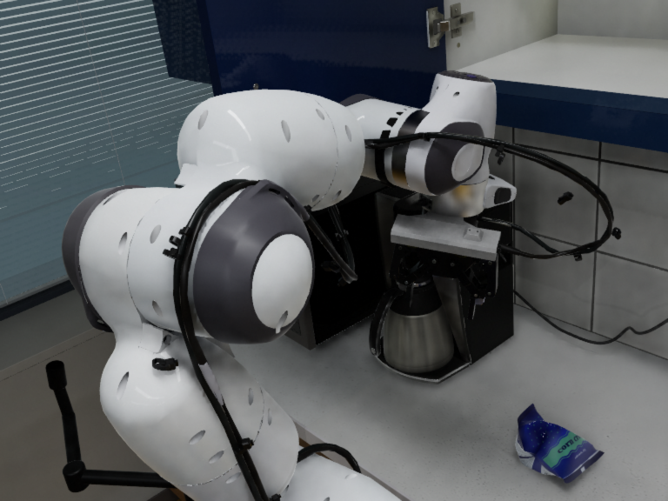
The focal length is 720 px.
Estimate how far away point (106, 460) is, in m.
2.281
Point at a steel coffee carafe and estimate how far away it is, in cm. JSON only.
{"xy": [417, 325], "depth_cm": 146.9}
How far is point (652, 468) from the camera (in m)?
1.216
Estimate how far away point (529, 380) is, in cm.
146.6
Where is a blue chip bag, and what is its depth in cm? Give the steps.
Pixel: (541, 448)
Endpoints: (536, 471), (565, 428)
Size in the image = sqrt((565 - 536)^2 + (471 - 428)^2) = 52 px
Real size: about 8.8 cm
Distance from the camera = focal length * real size / size in the image = 720 * 8.8 / 52 = 121.8 cm
